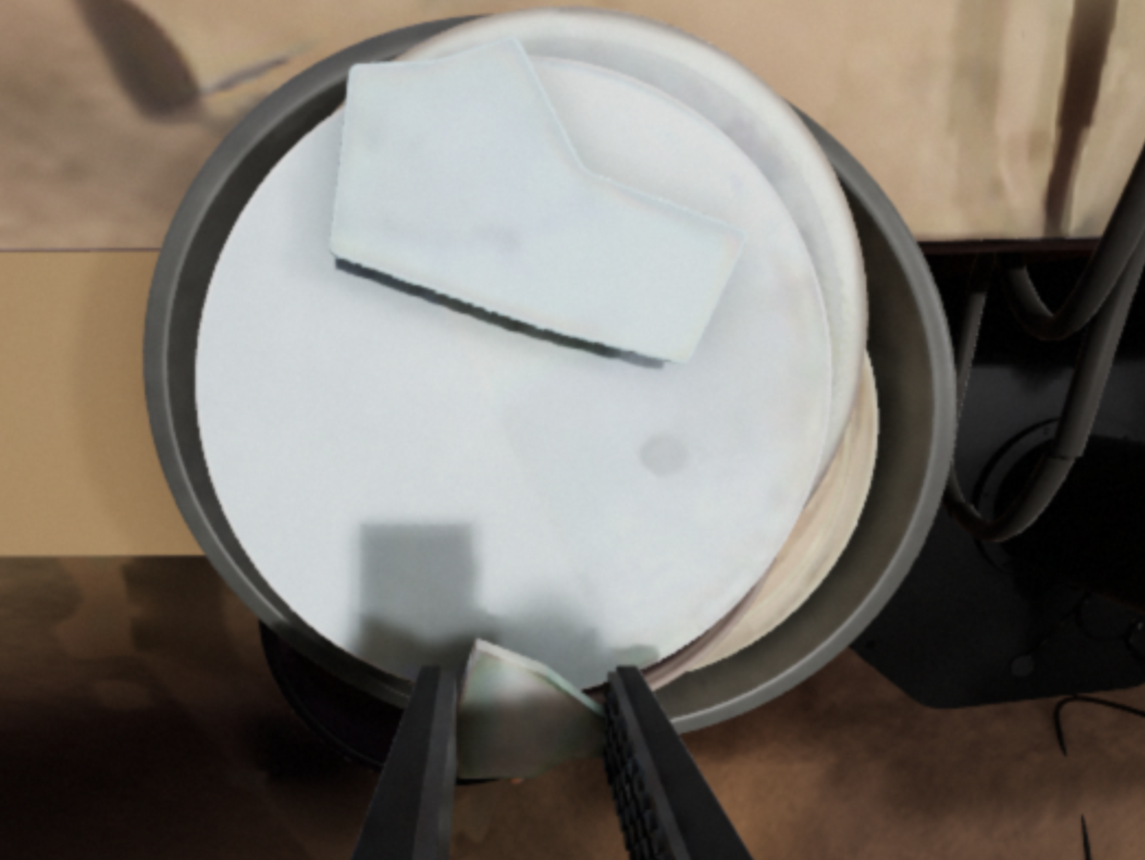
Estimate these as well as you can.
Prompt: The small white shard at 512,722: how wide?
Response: 3.0 centimetres

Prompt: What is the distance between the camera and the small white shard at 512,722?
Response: 12.7 centimetres

